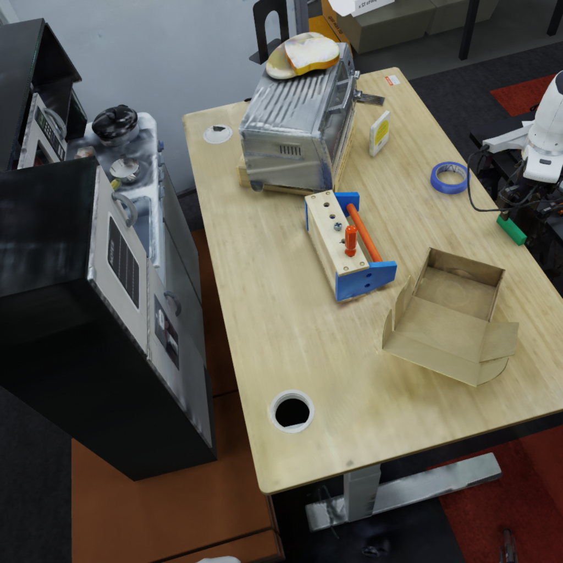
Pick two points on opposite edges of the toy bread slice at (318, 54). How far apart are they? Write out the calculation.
Actual size: about 13.3 cm
Opposite edges: (287, 59), (339, 51)
Size in pixels = sqrt((339 - 287)^2 + (59 - 51)^2) = 53 px
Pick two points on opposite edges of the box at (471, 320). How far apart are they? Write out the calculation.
Actual size: about 23.1 cm
Opposite edges: (399, 293), (516, 338)
Size in pixels = sqrt((516 - 399)^2 + (338 - 293)^2) = 125 px
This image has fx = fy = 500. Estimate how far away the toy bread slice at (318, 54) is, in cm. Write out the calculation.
Distance from the camera = focal length * actual size / size in pixels = 500 * 13.3 / 53 = 125.5 cm
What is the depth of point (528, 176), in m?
1.000
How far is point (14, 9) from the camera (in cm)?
157.8
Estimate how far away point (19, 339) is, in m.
0.880
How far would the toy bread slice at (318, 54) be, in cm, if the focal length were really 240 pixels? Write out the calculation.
Distance from the camera = focal length * actual size / size in pixels = 240 * 13.3 / 53 = 60.2 cm
